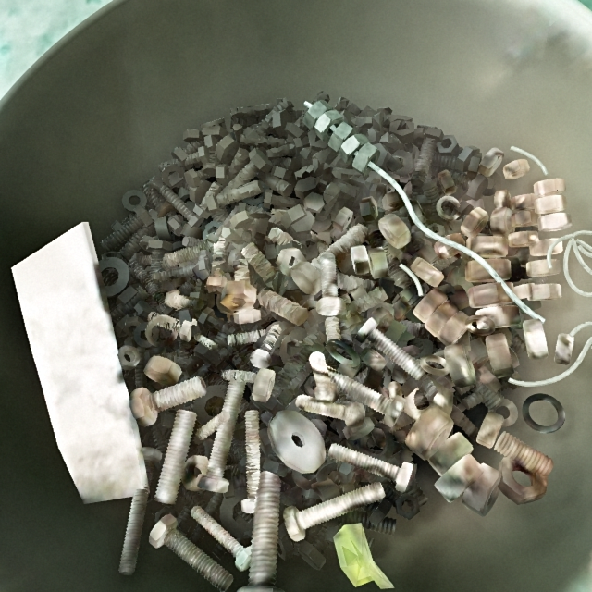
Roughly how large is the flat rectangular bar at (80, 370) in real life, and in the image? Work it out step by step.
True span ≈ 12.5 cm
Edges: (49, 243), (113, 499)
Apparent span = sqrt((113 - 49)^2 + (499 - 243)^2) = 264 px
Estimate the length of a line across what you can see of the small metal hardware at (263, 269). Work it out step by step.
True span ≈ 5.9 cm
Edges: (258, 212), (269, 323)
Apparent span = sqrt((269 - 258)^2 + (323 - 212)^2) = 112 px
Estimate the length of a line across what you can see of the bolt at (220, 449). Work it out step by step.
True span ≈ 5.0 cm
Edges: (210, 491), (238, 381)
Apparent span = sqrt((238 - 210)^2 + (491 - 381)^2) = 114 px
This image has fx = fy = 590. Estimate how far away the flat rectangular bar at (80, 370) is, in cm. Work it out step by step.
Distance = focal length * true span / apparent span = 590 * 12.5 / 264 = 27.9 cm
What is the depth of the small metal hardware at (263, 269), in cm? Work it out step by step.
Distance = focal length * true span / apparent span = 590 * 5.9 / 112 = 31.1 cm
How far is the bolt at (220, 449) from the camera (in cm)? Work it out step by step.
Distance = focal length * true span / apparent span = 590 * 5.0 / 114 = 25.9 cm
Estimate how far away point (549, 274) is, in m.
0.287
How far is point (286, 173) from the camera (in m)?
0.317
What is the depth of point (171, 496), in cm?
26.9
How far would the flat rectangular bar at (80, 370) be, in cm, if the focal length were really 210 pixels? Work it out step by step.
Distance = focal length * true span / apparent span = 210 * 12.5 / 264 = 9.9 cm
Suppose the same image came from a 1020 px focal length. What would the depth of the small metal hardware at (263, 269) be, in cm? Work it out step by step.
Distance = focal length * true span / apparent span = 1020 * 5.9 / 112 = 53.7 cm
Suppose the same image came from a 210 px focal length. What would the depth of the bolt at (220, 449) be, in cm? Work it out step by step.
Distance = focal length * true span / apparent span = 210 * 5.0 / 114 = 9.2 cm
